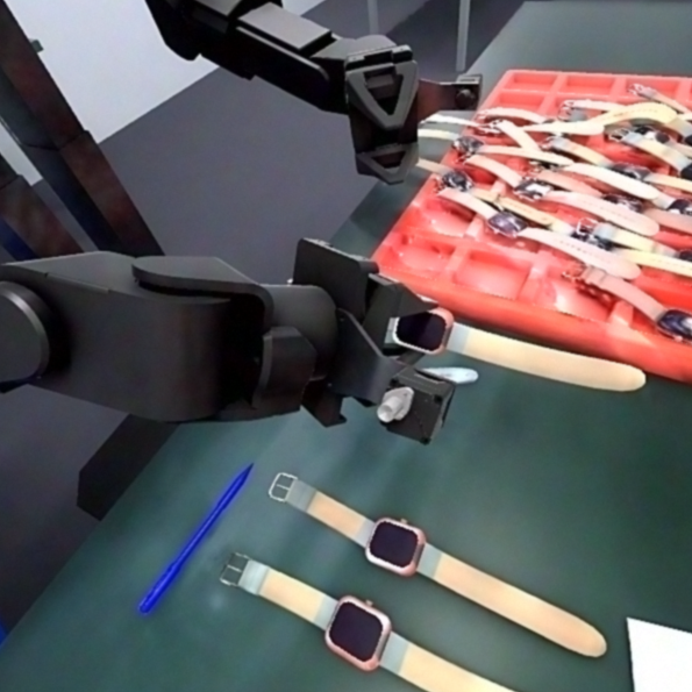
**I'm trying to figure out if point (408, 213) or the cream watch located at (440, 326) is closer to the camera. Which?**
the cream watch located at (440, 326)

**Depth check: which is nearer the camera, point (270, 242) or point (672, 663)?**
point (672, 663)

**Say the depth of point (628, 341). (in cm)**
37.6 cm

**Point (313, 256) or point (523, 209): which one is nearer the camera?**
point (313, 256)

